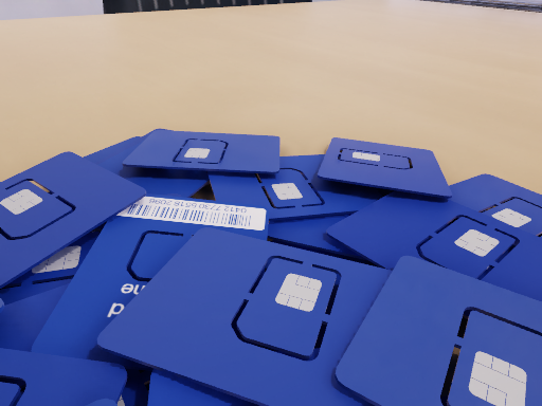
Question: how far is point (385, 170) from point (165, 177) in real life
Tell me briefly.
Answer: In the real scene, point (165, 177) and point (385, 170) are separated by 79 millimeters, point to point.

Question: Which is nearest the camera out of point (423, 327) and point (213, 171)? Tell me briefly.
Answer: Between point (423, 327) and point (213, 171), the one that comes first in depth is point (423, 327).

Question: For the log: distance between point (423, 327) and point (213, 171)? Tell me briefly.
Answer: Point (423, 327) and point (213, 171) are 90 millimeters apart.

